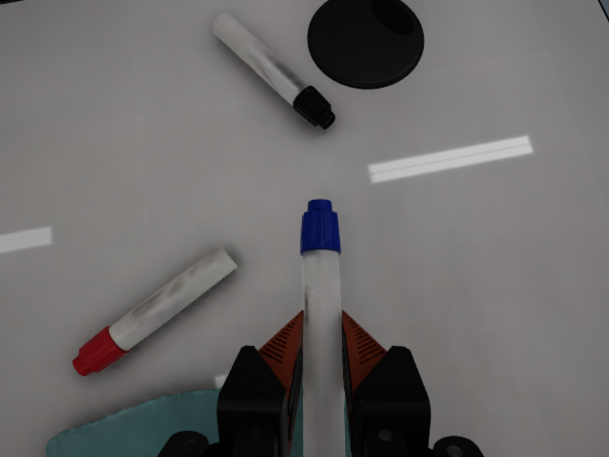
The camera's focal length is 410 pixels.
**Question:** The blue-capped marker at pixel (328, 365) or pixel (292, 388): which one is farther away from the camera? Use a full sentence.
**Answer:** Of the two, the blue-capped marker at pixel (328, 365) and pixel (292, 388), the farther is the blue-capped marker at pixel (328, 365).

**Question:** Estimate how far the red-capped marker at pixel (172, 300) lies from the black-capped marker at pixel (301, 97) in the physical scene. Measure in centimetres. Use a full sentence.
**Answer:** From the black-capped marker at pixel (301, 97) to the red-capped marker at pixel (172, 300) it is 15.8cm.

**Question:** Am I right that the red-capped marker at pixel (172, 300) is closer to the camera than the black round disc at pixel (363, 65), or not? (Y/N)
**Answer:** Y.

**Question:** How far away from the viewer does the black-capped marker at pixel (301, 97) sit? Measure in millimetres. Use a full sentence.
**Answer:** The black-capped marker at pixel (301, 97) appears at a camera distance of 283mm.

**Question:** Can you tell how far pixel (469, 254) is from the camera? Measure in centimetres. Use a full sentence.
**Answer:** Pixel (469, 254) is at a depth of 27.5cm.

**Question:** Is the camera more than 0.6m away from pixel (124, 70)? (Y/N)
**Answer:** N.

